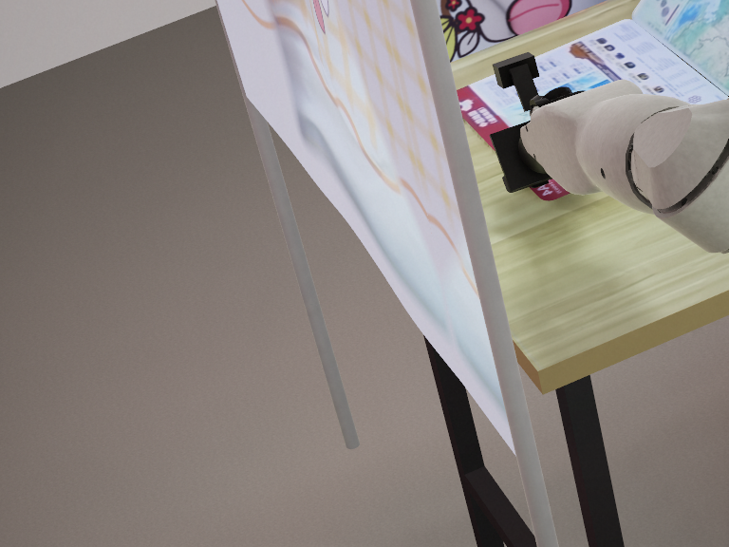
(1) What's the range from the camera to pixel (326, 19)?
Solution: 232 centimetres from the camera.
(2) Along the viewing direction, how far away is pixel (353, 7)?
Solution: Its depth is about 217 centimetres.
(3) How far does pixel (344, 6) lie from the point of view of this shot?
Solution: Roughly 222 centimetres.
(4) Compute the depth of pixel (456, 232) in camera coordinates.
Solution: Maybe 209 centimetres.
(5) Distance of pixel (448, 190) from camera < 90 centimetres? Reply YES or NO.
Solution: NO
